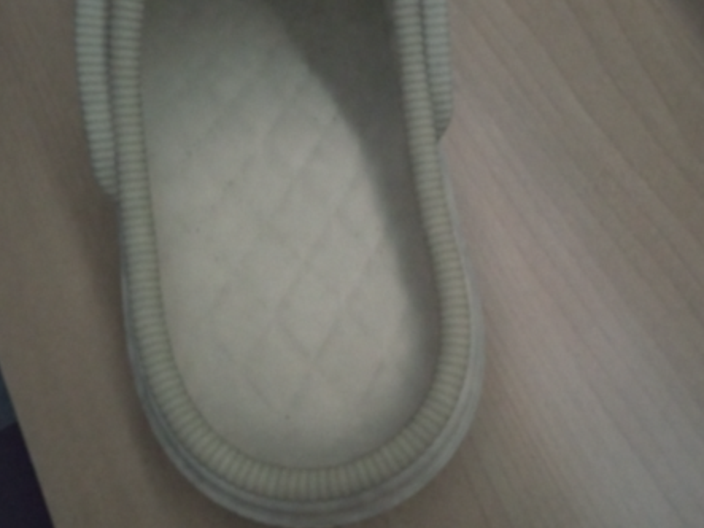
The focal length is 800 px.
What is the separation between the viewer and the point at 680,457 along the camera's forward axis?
0.221m

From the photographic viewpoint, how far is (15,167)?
0.259 meters

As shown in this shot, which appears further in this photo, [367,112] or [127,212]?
[367,112]

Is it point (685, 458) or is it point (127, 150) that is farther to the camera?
point (685, 458)

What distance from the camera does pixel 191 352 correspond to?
0.195m

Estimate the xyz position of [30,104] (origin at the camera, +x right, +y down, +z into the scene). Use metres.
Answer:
(-0.106, -0.053, 0.267)

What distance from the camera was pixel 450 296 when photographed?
0.594 feet

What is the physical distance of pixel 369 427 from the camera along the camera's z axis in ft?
0.625

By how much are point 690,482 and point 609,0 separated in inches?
6.27

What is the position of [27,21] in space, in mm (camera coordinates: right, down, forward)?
(-111, -83, 278)

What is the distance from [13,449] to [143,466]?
42.6 cm

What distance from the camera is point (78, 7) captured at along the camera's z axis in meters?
0.178

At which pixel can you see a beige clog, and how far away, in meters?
(251, 201), 0.215 meters

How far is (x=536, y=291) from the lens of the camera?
238mm

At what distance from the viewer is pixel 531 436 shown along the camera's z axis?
22.5cm

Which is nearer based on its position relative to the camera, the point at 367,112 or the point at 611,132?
the point at 367,112

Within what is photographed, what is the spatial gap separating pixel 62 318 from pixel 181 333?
0.065 metres

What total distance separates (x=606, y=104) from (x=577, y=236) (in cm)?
4.8
